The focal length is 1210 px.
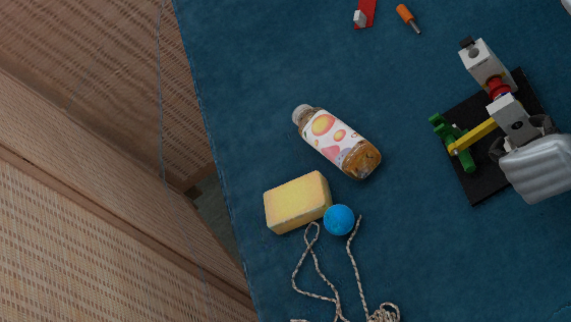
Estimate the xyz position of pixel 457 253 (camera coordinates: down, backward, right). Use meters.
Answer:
(0.136, -1.801, 0.255)

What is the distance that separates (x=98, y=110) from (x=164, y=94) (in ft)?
0.521

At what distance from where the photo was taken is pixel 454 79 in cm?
194.6

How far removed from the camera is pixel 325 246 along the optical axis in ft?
6.363

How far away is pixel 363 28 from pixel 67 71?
2.805ft

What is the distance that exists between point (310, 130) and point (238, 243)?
0.231 metres

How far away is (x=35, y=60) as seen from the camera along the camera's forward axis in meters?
2.635

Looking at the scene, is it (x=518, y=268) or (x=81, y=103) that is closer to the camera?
(x=518, y=268)

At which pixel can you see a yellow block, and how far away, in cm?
(304, 202), 195.9 cm

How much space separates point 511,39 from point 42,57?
1.142m

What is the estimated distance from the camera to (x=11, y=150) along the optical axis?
2117 millimetres

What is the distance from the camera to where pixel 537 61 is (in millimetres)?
1875

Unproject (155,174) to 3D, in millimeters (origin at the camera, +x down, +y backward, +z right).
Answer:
(34, -2998, -324)

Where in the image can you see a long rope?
[341,316]

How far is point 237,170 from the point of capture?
211.6 centimetres

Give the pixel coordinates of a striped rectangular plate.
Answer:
(363,20)

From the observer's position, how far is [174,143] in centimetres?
295.4

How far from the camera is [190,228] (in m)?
2.806
